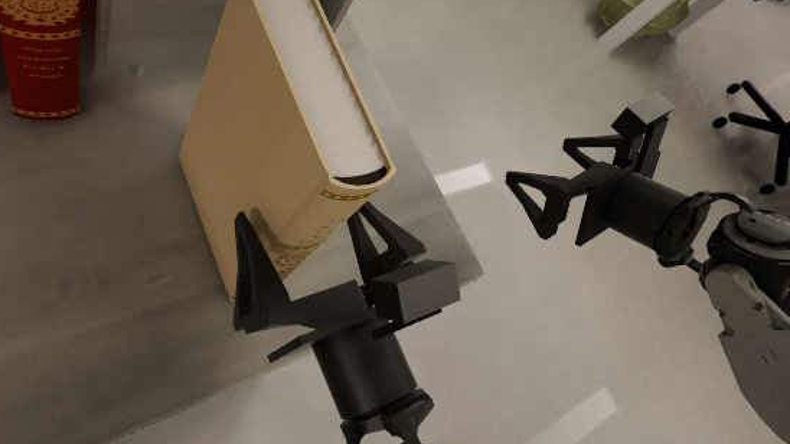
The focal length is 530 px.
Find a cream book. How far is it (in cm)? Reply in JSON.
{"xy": [317, 157], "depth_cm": 29.0}
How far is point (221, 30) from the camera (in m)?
0.359
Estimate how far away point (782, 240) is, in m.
0.402
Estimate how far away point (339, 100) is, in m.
0.315
